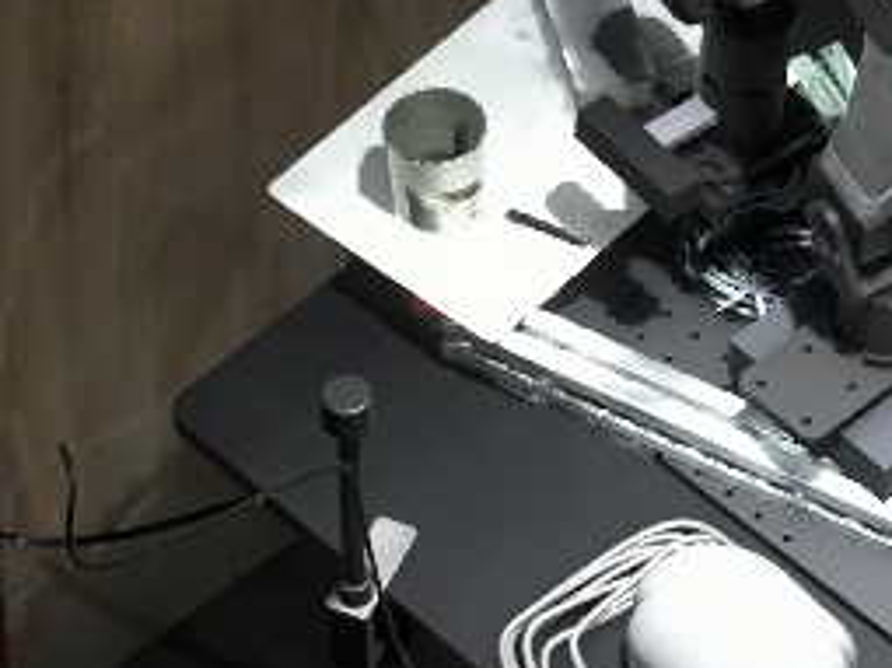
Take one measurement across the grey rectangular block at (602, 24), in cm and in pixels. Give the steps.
True size ~ 5.8 cm
Edge pixels: (552, 41), (636, 14)
Size in the image = sqrt((636 - 552)**2 + (41 - 14)**2) = 88 px
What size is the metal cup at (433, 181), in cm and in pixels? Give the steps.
True size ~ 9.3 cm
Edge pixels: (433, 87), (433, 233)
Size in the image = 233 - 87 = 146 px
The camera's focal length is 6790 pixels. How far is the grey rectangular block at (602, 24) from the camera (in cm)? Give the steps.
Depth = focal length * true size / size in the image = 6790 * 5.8 / 88 = 447.5 cm
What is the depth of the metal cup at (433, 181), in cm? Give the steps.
Depth = focal length * true size / size in the image = 6790 * 9.3 / 146 = 432.5 cm
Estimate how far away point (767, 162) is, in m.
4.29
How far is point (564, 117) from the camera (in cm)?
441.6
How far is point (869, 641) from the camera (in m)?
4.25
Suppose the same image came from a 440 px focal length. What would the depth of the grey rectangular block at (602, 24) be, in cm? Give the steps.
Depth = focal length * true size / size in the image = 440 * 5.8 / 88 = 29.0 cm
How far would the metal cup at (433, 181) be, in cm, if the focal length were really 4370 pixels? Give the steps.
Depth = focal length * true size / size in the image = 4370 * 9.3 / 146 = 278.4 cm
